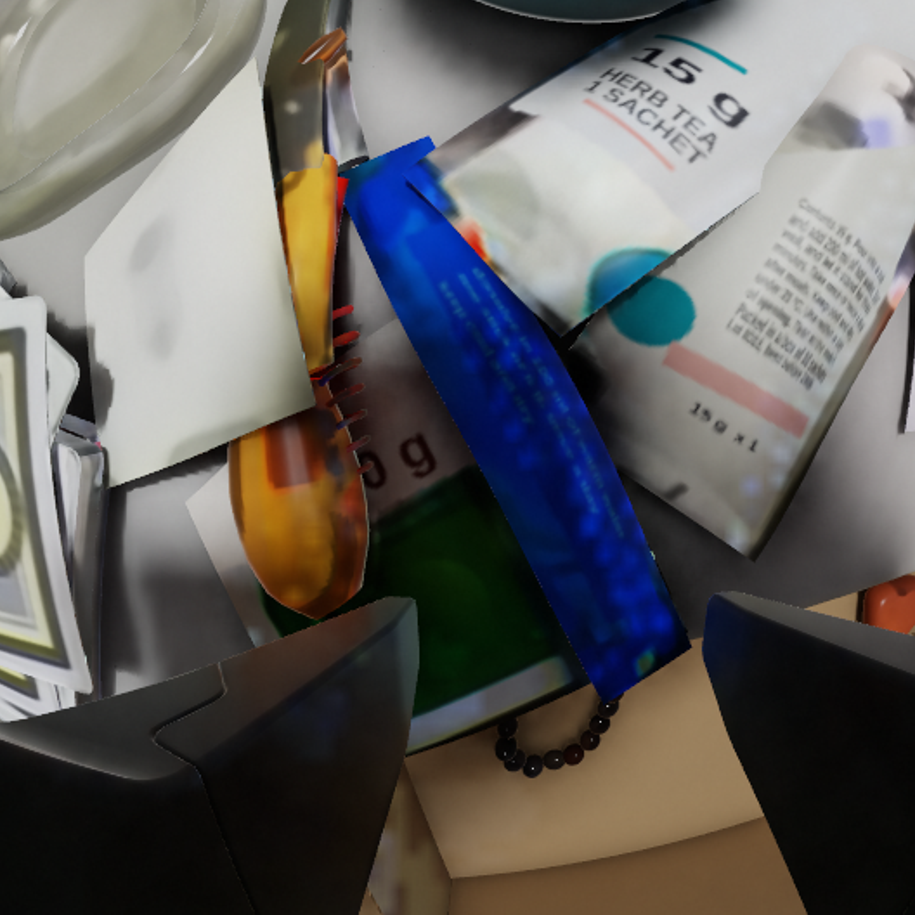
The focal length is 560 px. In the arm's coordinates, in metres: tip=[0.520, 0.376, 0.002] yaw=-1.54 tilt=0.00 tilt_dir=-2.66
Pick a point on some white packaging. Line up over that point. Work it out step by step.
White packaging: pixel (735, 357)
Going straight down, the gripper lands at: (554, 592)
Offset right in the picture ≈ 0.030 m
Offset up in the picture ≈ 0.040 m
Picture right, in the arm's axes = (cos(yaw), sin(yaw)) = (cos(-1.54), sin(-1.54)) = (0.031, -1.000)
Picture up, in the arm's axes = (-sin(yaw), cos(yaw)) = (1.000, 0.031)
Move = offset right × picture right + offset up × picture up = 0.030 × (0.031, -1.000) + 0.040 × (1.000, 0.031) = (0.041, -0.029) m
Target = tip + move = (0.520, 0.376) + (0.041, -0.029) = (0.561, 0.347) m
Length of the move = √(0.041² + (-0.029)²) = 0.050 m
Lined up before the move (within 0.02 m)? 0.050 ≥ 0.02, so no
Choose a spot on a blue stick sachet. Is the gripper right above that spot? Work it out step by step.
Blue stick sachet: pixel (614, 558)
Going straight down, the gripper lands at: (554, 592)
Offset right in the picture ≈ 0.009 m
Offset up in the picture ≈ 0.006 m
Picture right, in the arm's axes = (cos(yaw), sin(yaw)) = (cos(-1.54), sin(-1.54)) = (0.031, -1.000)
Picture up, in the arm's axes = (-sin(yaw), cos(yaw)) = (1.000, 0.031)
Move = offset right × picture right + offset up × picture up = 0.009 × (0.031, -1.000) + 0.006 × (1.000, 0.031) = (0.006, -0.009) m
Target = tip + move = (0.520, 0.376) + (0.006, -0.009) = (0.526, 0.367) m
Length of the move = √(0.006² + (-0.009)²) = 0.011 m
Lined up (within 0.02 m)? 0.011 < 0.02, so yes
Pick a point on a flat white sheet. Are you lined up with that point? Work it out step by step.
Flat white sheet: pixel (156, 387)
Going straight down, the gripper lands at: (554, 592)
Offset right in the picture ≈ -0.074 m
Offset up in the picture ≈ 0.036 m
Picture right, in the arm's axes = (cos(yaw), sin(yaw)) = (cos(-1.54), sin(-1.54)) = (0.031, -1.000)
Picture up, in the arm's axes = (-sin(yaw), cos(yaw)) = (1.000, 0.031)
Move = offset right × picture right + offset up × picture up = -0.074 × (0.031, -1.000) + 0.036 × (1.000, 0.031) = (0.034, 0.075) m
Target = tip + move = (0.520, 0.376) + (0.034, 0.075) = (0.554, 0.451) m
Length of the move = √(0.034² + 0.075²) = 0.082 m
Lined up (within 0.02 m)? 0.082 ≥ 0.02, so no
